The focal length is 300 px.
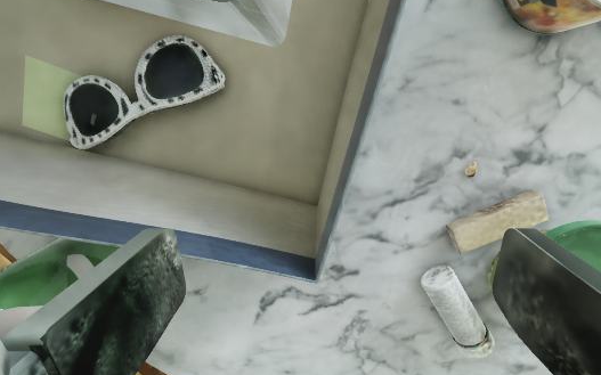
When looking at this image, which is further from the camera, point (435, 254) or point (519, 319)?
point (435, 254)

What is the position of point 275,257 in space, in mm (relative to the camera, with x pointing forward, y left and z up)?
(153, 11, -36)

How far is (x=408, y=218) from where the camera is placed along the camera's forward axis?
249 mm

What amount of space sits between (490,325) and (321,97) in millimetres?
270

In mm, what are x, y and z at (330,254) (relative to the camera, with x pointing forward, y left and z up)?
(264, -29, -62)

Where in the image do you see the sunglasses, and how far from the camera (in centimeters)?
(205,74), 21.9 centimeters

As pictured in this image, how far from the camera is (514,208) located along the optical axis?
22.4 centimetres

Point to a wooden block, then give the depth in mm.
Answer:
[530,205], 222 mm

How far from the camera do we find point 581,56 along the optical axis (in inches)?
8.11

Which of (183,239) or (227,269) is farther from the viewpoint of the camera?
(227,269)

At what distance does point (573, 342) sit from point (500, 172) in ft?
0.72

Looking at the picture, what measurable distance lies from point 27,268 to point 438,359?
0.35 meters

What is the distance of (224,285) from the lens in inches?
11.07

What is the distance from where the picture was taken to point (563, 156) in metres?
0.23

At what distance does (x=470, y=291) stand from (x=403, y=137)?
0.16 metres

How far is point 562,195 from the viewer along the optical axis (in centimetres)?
23.3

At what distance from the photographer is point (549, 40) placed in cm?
20.6

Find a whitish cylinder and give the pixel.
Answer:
(476, 337)

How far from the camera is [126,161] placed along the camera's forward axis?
252mm

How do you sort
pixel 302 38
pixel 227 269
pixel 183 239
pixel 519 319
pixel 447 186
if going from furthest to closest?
pixel 227 269 → pixel 447 186 → pixel 302 38 → pixel 183 239 → pixel 519 319
